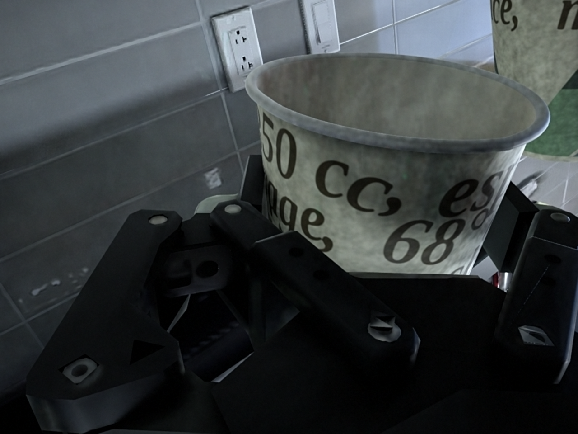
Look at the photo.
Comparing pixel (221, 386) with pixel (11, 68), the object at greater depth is pixel (11, 68).
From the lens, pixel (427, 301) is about 3.8 in away.
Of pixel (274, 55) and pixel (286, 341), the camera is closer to pixel (286, 341).
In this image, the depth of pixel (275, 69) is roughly 6.3 in.
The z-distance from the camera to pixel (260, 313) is 4.2 in.
